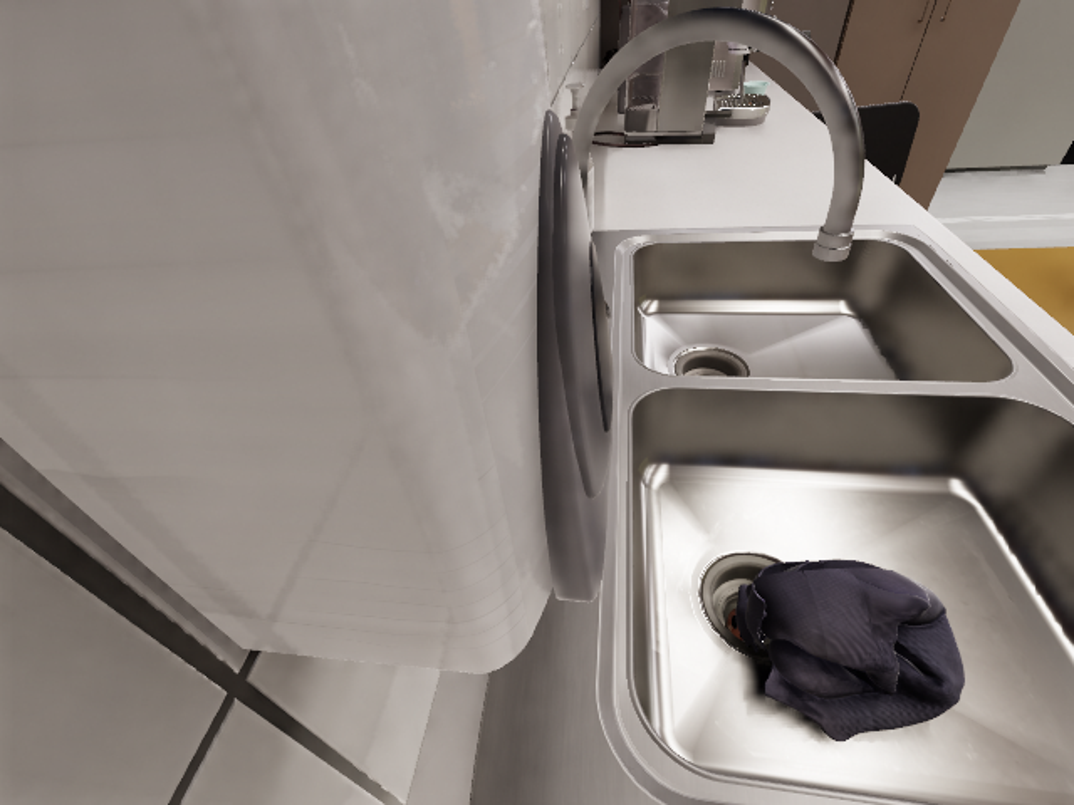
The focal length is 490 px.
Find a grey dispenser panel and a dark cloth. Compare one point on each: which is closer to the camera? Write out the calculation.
Grey dispenser panel: at (588, 413), depth ≈ 11.8 cm
Dark cloth: at (851, 631), depth ≈ 38.5 cm
Depths: 11.8 < 38.5
Closer to the camera: grey dispenser panel
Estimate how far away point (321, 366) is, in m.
0.068
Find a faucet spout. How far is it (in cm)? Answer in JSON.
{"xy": [836, 247], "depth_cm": 33.6}
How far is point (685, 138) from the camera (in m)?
1.228
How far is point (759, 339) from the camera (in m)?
0.812
